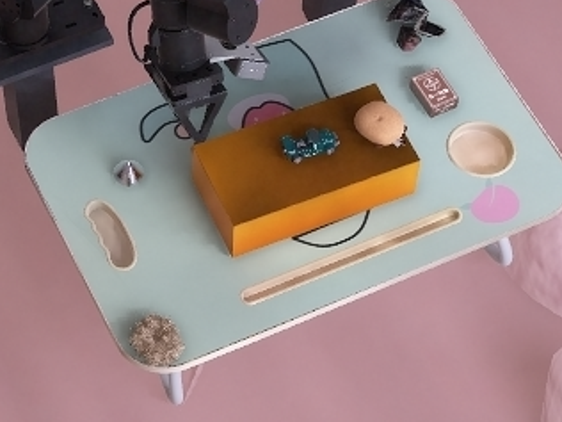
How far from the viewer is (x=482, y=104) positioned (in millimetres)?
2514

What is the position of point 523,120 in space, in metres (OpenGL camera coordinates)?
(0.307, 0.115, -2.503)

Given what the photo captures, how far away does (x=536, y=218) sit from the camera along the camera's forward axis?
2.422 m

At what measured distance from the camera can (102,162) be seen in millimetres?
2442

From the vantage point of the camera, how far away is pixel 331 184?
2352 millimetres

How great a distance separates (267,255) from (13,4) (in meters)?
0.434

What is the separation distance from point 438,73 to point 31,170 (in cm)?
53.1

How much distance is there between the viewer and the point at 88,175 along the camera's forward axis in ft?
7.974

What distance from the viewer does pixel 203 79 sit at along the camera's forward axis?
225.0 centimetres

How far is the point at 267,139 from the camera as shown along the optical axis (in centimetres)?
238.5

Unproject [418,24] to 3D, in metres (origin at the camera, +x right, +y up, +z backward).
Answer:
(0.177, 0.240, -2.540)

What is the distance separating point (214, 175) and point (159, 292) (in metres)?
0.155

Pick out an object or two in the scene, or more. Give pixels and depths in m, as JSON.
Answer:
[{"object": "orange box", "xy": [255, 214], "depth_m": 2.324}, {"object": "fuzzy brown ball", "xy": [153, 333], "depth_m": 2.293}]

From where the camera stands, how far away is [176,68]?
2.261 meters

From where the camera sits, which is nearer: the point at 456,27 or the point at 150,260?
the point at 150,260

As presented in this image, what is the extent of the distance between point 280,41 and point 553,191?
407 millimetres
